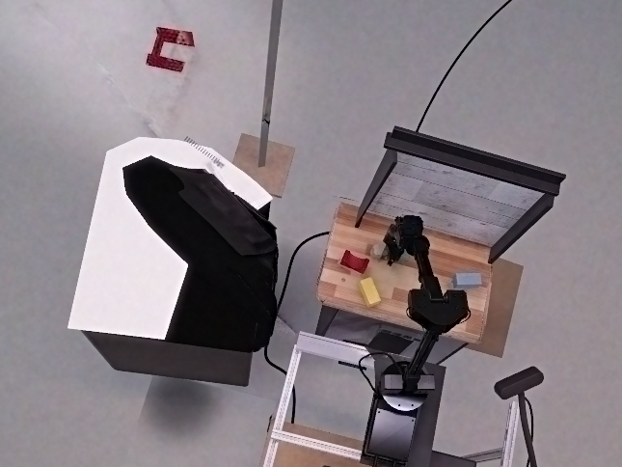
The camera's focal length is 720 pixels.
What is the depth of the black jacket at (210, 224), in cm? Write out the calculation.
Actual span ≈ 47.1 cm
Edge pixels: (154, 156), (276, 304)
Span in pixels = sqrt((276 - 154)^2 + (304 - 156)^2) = 192 px
Depth = focal length * actual span / span in pixels = 720 * 47.1 / 192 = 176.6 cm
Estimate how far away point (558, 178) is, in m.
1.39
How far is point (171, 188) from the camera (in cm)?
170.1
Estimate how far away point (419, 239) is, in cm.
141.5
